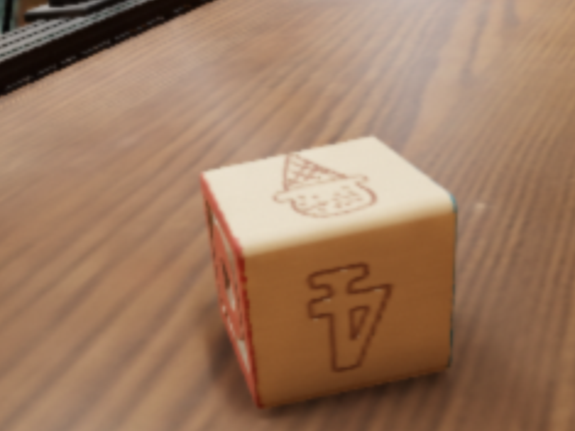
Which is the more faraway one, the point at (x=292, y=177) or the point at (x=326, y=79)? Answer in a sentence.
In terms of distance to the camera, between the point at (x=292, y=177) and the point at (x=326, y=79) the larger belongs to the point at (x=326, y=79).

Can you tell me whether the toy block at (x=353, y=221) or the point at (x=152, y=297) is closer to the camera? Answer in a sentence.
When the toy block at (x=353, y=221) and the point at (x=152, y=297) are compared by distance to the camera, the closer is the toy block at (x=353, y=221).

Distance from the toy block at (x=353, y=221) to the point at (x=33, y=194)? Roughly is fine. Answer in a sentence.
The actual distance between the point at (x=33, y=194) and the toy block at (x=353, y=221) is close to 5 inches.

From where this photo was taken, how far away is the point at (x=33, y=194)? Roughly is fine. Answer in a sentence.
The camera is separated from the point at (x=33, y=194) by 8 inches.

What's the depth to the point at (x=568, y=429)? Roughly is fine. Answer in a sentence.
The camera is separated from the point at (x=568, y=429) by 4 inches.

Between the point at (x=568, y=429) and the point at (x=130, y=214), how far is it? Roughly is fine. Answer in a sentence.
The direct distance between the point at (x=130, y=214) and the point at (x=568, y=429) works out to 4 inches.

